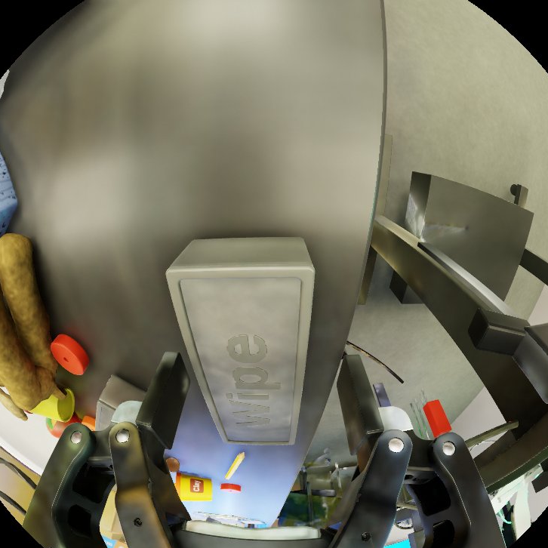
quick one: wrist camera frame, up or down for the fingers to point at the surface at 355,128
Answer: Up.
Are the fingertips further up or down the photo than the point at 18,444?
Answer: Up.
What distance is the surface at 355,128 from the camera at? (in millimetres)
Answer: 73 mm.
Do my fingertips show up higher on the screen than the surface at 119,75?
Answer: No.
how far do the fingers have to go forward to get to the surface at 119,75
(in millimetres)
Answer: 17 mm.
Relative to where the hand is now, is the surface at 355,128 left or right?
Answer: Right.
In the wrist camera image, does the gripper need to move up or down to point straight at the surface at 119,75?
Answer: Up.
